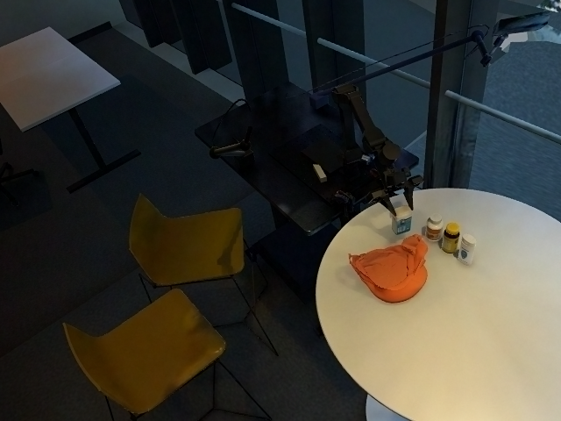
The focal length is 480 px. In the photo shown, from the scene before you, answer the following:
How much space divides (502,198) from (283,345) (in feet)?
4.689

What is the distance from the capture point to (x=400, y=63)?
2172mm

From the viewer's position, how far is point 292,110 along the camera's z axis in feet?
7.925

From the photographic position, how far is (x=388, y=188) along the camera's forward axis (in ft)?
5.134

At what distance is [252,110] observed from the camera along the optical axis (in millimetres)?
2475

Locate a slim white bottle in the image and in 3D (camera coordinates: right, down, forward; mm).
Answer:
(466,260), at (602, 163, 1554)

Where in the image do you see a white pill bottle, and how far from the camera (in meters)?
[432,231], 1.622 meters

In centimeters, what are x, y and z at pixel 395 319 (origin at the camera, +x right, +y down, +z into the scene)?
(35.3, 33.4, 147.2)

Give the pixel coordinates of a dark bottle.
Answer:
(449, 245)

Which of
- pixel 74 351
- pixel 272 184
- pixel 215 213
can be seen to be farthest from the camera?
pixel 215 213

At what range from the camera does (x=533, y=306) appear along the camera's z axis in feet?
4.722

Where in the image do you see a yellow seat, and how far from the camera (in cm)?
[153, 343], 193.8 cm

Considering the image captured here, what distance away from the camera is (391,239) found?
1.688 metres

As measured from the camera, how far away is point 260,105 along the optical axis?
8.177 feet

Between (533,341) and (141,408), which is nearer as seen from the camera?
(533,341)

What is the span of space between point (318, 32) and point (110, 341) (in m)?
2.200

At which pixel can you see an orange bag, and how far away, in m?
(397, 274), 1.581 m

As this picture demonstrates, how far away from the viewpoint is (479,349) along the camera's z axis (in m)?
1.371

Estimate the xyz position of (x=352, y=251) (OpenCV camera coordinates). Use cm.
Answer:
(25.2, 14.2, 167.7)

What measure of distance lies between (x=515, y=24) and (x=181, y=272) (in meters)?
1.667

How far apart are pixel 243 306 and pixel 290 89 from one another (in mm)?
1281

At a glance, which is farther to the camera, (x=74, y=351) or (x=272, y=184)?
(x=272, y=184)
